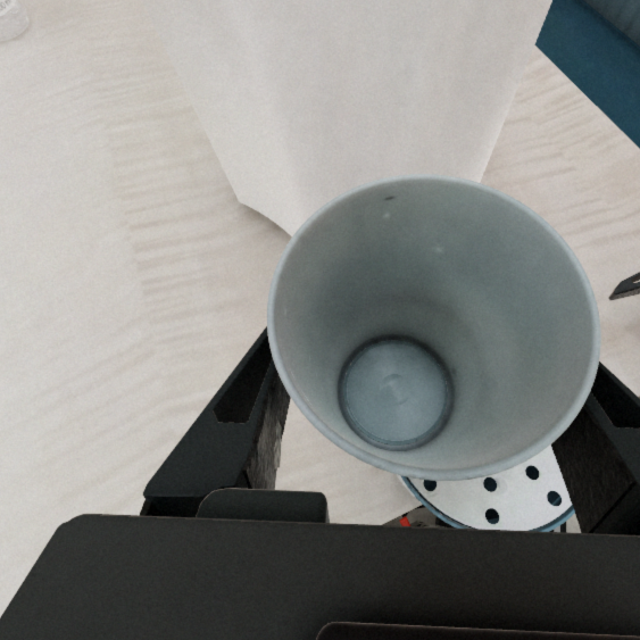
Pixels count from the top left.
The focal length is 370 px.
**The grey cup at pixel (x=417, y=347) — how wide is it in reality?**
7.4 centimeters

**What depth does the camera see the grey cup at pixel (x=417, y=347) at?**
19.0 centimeters

